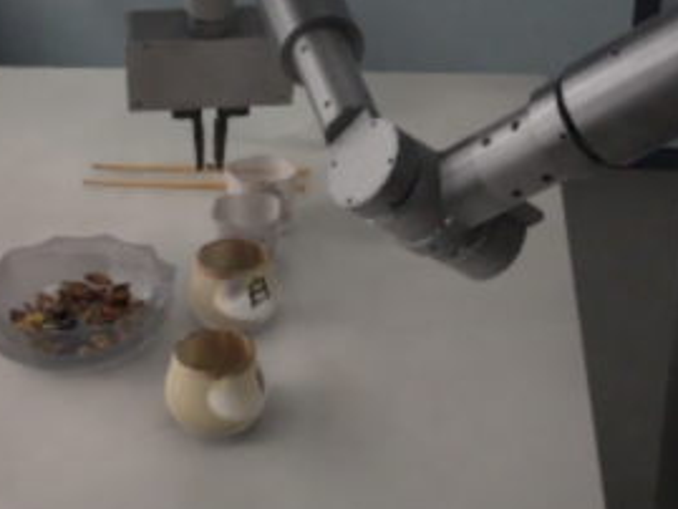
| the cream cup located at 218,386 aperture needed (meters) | 0.08 |
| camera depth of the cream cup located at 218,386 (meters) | 1.11 |
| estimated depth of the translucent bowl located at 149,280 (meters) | 1.29 |
